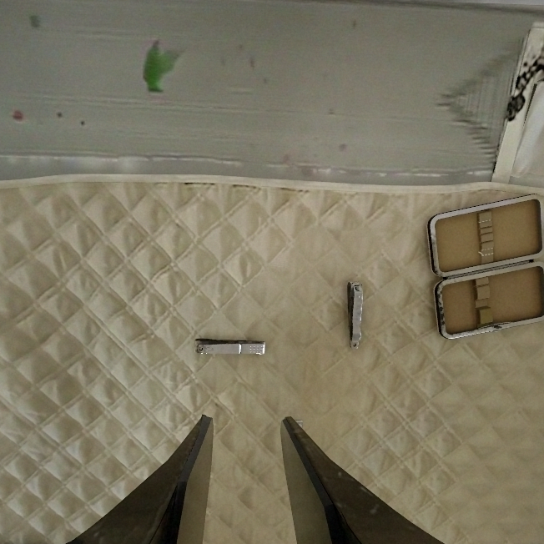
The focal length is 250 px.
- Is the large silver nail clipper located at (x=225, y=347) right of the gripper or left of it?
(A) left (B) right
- (A) left
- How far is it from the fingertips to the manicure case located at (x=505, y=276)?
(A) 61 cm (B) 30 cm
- (B) 30 cm
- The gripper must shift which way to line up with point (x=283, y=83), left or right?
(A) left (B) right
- (B) right
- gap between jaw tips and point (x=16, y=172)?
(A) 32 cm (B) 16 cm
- (A) 32 cm
